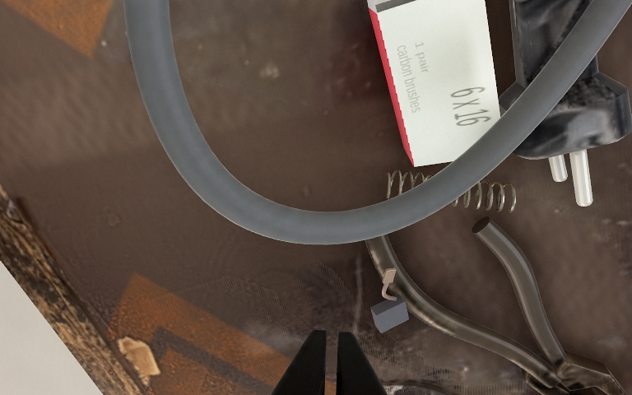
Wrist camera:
> Estimate depth: the coil spring near x=490, y=184. Report lengths in m. Format: JSON
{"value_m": 0.178}
> Determine the distance from the grey power cord near x=548, y=82 to the pliers near x=580, y=375. Report lengths in m. Format: JSON
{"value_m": 0.140}
> How far is the pliers near x=580, y=375 from where the picture was taken? Report lengths in m. Format: JSON
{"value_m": 0.213}
> camera to the surface at x=300, y=217 longer than camera to the grey carbon brush near x=386, y=321? Format: JSON
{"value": false}
> Find the depth of the grey power cord near x=548, y=82. Report lengths in m. Format: JSON
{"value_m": 0.132}
